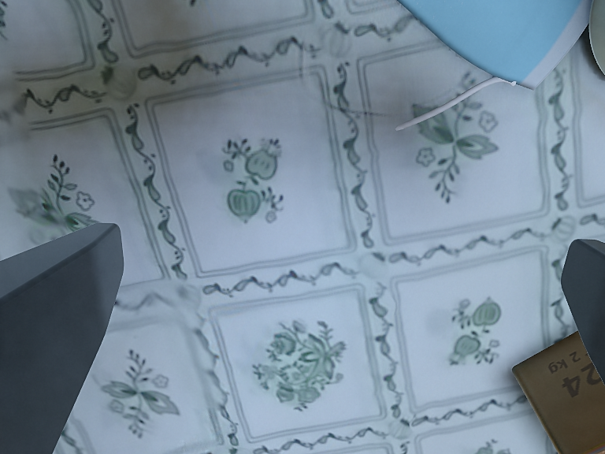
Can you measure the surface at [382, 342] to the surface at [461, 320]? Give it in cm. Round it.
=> It comes to 4 cm.
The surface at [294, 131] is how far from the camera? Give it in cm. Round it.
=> I'd estimate 24 cm.
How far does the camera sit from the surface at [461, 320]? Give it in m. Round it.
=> The camera is 0.28 m from the surface at [461, 320].
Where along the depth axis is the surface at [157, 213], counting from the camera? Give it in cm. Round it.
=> About 25 cm.
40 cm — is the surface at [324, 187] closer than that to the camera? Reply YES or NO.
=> YES
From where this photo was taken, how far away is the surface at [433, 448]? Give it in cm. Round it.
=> Roughly 31 cm from the viewpoint.
